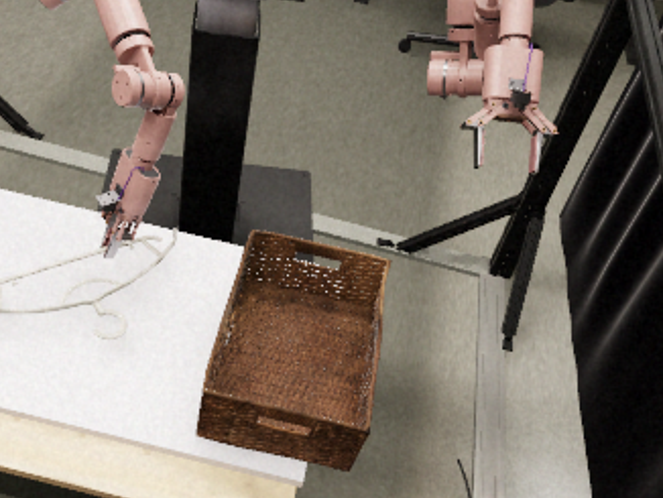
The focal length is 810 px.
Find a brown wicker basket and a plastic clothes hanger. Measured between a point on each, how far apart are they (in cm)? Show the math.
Brown wicker basket: pixel (324, 352), depth ≈ 144.3 cm
Plastic clothes hanger: pixel (98, 305), depth ≈ 140.4 cm
Offset across the image ≈ 40.1 cm
Depth offset = 144.3 − 140.4 = 3.9 cm
Total distance = √(offset across the image² + depth offset²) = √(40.1² + 3.9²) = 40.3 cm
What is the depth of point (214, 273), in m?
1.559
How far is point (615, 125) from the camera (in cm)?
247.7
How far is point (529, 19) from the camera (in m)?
1.257
